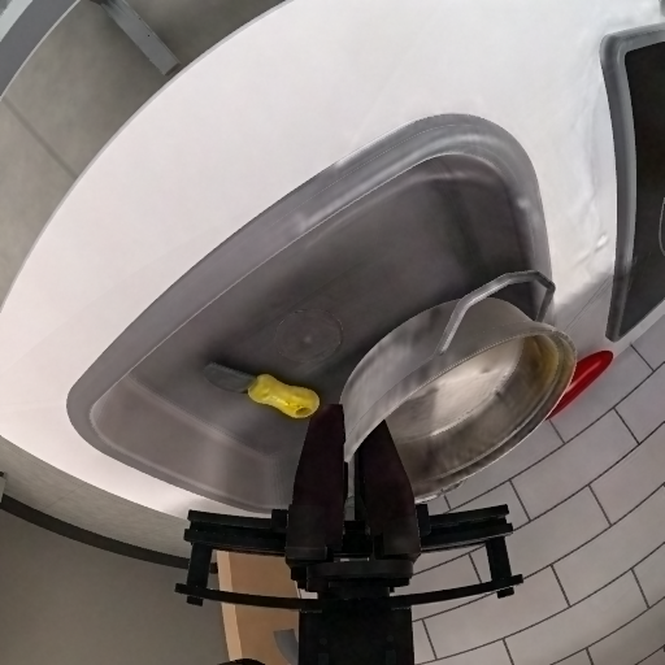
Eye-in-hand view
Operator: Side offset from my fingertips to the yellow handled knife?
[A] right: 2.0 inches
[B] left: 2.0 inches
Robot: B
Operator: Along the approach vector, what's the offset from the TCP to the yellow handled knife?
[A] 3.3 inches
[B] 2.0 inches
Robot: B
